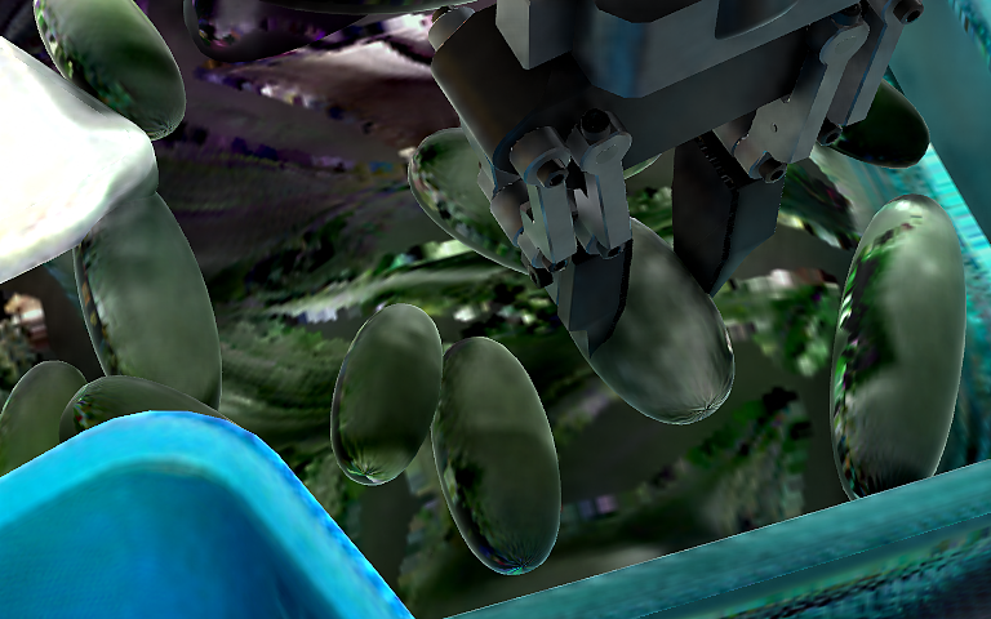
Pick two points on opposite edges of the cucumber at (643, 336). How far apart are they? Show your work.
Real size ≈ 2.9 cm
Edge pixels: (597, 374), (703, 289)
Size in the image = √((703 − 597)² + (374 − 289)²) = 136 px
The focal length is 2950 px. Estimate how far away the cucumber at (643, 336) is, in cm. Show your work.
Depth = focal length × real size / size in the image = 2950 × 2.9 / 136 = 62.9 cm
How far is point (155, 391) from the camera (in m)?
0.693
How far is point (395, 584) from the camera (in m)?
0.715
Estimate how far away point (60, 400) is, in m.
0.702
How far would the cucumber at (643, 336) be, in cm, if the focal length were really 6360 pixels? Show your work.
Depth = focal length × real size / size in the image = 6360 × 2.9 / 136 = 135.6 cm
